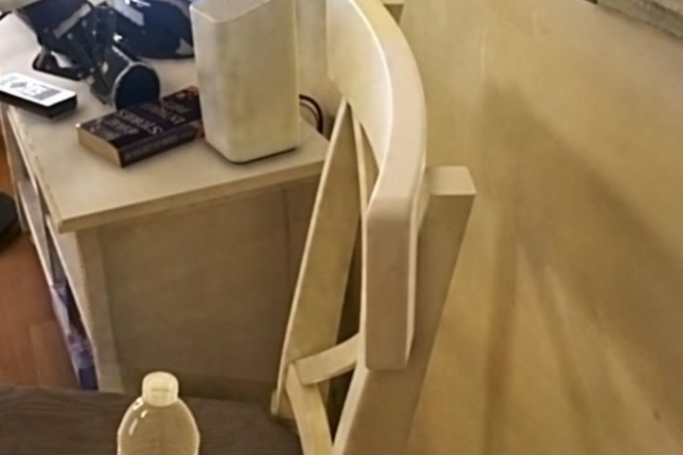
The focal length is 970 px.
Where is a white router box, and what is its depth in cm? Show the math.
Location: (227, 56)
Edge pixels: (196, 73), (296, 63)
Span in the image = √((296 - 196)² + (73 - 63)²) = 100 px
Physical span ≈ 12.7 cm
Depth = focal length × physical span / span in the image = 970 × 12.7 / 100 = 123.2 cm
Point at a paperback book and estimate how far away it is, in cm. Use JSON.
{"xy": [145, 135], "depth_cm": 124.0}
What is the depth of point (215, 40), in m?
1.14
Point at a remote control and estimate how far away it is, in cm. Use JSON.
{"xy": [63, 103], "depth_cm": 138.9}
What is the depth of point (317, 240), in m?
0.90
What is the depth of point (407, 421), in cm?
57.3
